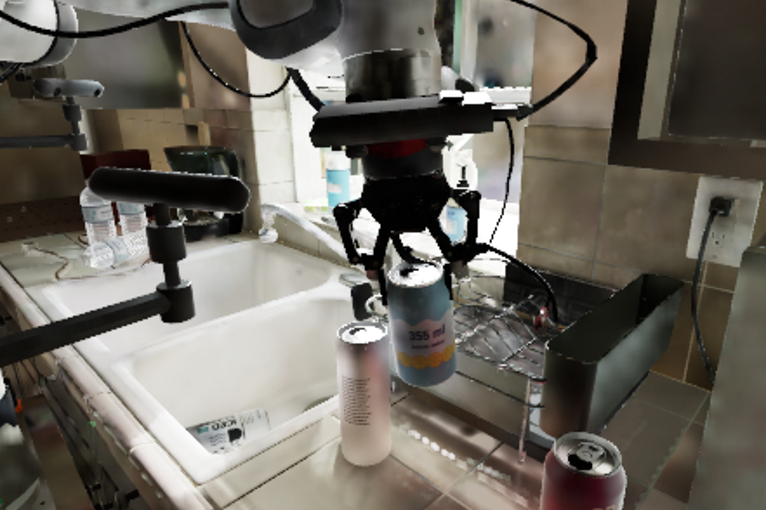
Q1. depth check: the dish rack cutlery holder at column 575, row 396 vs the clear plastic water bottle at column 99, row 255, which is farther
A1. The clear plastic water bottle

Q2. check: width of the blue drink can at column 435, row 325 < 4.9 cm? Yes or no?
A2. No

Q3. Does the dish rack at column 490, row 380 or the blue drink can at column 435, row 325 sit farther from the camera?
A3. The dish rack

